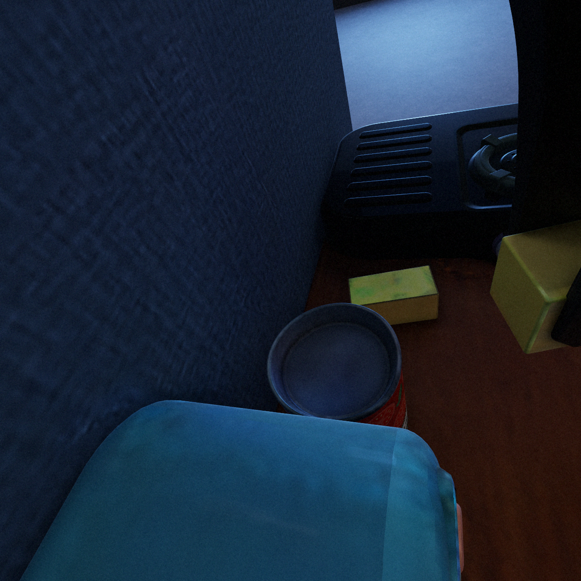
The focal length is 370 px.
Compute the depth of the yellow rectangular block @ (x=410, y=296) in camera coordinates. 25.9 cm
Compute the depth of point (x=277, y=17) in camera coordinates. 25.9 cm
Compute the depth of point (x=447, y=158) in camera coordinates. 33.0 cm
